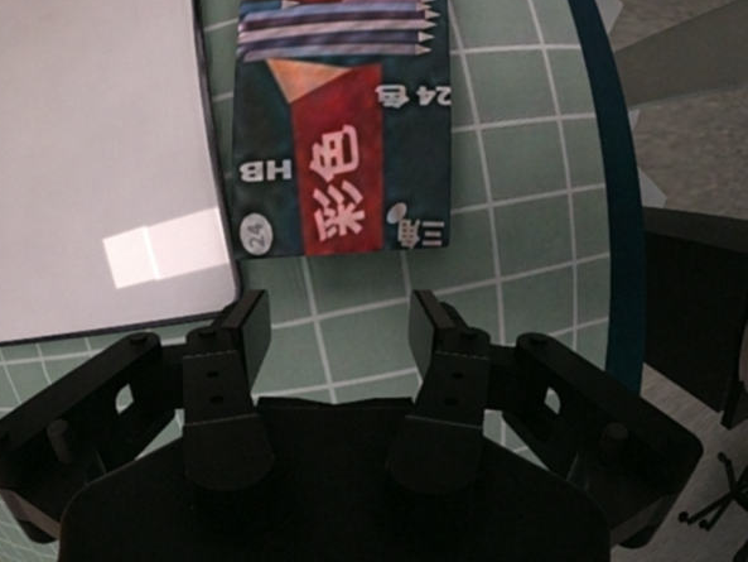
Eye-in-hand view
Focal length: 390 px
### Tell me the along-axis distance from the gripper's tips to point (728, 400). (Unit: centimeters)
Approx. 3.5 cm.

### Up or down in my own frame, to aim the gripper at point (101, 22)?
Up.

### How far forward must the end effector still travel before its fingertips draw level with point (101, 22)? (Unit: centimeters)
Approx. 5.0 cm.

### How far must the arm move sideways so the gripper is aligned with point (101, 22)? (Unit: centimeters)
Left 12.8 cm.

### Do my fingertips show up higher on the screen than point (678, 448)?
Yep.

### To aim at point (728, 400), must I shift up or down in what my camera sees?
Down.

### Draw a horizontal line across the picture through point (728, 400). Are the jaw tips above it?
Yep.

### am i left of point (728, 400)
Yep.

